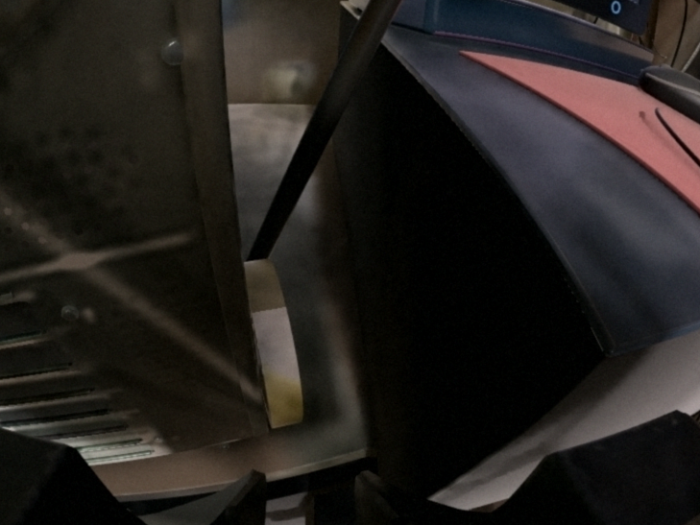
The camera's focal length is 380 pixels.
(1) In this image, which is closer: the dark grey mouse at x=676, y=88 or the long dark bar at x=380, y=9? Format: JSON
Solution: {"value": "long dark bar"}
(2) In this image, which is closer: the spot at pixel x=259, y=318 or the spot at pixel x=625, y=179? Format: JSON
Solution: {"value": "spot at pixel x=625, y=179"}
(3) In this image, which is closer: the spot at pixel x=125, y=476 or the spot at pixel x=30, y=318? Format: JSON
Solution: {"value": "spot at pixel x=30, y=318"}
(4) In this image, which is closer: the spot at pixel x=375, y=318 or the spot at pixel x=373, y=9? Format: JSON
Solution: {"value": "spot at pixel x=373, y=9"}
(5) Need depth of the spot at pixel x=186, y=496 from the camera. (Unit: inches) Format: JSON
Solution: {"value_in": 8.8}
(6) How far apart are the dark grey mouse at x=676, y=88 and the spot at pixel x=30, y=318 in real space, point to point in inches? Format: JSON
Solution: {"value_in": 15.3}
